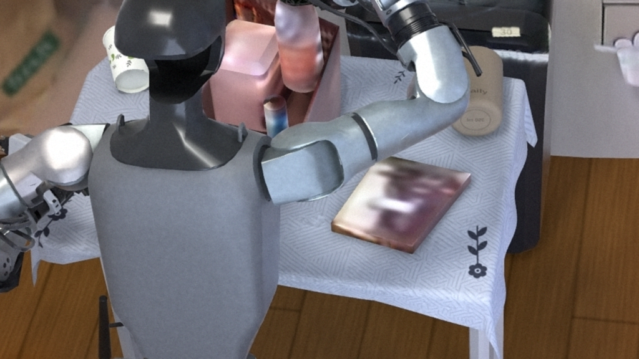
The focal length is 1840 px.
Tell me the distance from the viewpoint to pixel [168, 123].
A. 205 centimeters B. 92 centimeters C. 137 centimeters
A
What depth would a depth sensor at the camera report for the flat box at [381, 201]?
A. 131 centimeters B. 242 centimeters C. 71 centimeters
B
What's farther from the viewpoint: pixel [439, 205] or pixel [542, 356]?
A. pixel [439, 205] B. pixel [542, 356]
B
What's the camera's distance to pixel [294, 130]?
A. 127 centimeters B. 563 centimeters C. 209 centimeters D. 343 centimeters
C
